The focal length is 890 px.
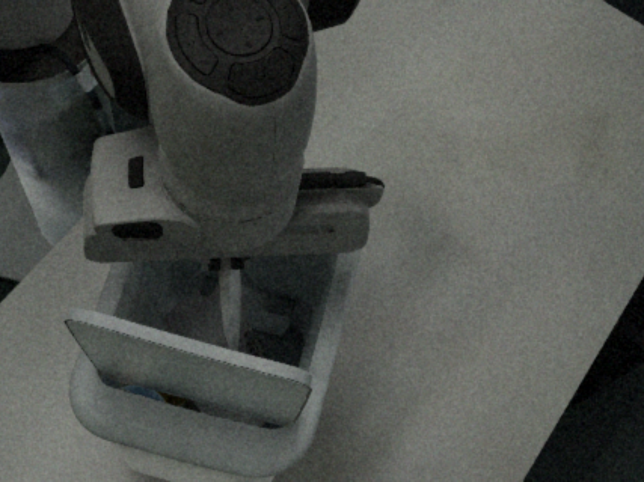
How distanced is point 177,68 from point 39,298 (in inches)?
26.78

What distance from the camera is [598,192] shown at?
1.175 m

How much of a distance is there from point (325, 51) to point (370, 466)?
0.558m

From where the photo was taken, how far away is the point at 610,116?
122.7 cm

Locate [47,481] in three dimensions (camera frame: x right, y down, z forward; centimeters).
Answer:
(-29.4, 25.8, 94.5)

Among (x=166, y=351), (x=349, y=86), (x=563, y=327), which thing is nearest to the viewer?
(x=166, y=351)

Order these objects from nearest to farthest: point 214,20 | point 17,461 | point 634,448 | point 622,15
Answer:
point 214,20 → point 17,461 → point 622,15 → point 634,448

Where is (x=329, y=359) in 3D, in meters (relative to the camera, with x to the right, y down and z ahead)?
(0.006, 0.091, 0.686)

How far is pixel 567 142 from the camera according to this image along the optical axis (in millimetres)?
1202

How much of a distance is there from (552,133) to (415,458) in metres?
0.484

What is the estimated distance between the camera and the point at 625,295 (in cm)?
111.8

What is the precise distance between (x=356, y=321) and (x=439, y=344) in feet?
0.335

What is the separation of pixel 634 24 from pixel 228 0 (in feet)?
3.362

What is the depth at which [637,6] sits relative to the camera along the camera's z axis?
230.1 cm

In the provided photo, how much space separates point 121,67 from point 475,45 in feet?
2.834

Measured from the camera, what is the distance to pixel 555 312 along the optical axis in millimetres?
1097

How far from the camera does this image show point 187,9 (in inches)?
16.50

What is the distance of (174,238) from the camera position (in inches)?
21.83

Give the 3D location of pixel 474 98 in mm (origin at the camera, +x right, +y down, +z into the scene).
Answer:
(207, -193, 1213)

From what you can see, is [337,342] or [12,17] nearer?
[337,342]

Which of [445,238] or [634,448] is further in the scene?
[634,448]

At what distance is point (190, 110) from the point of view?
0.428 meters

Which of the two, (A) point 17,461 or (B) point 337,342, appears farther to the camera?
(A) point 17,461
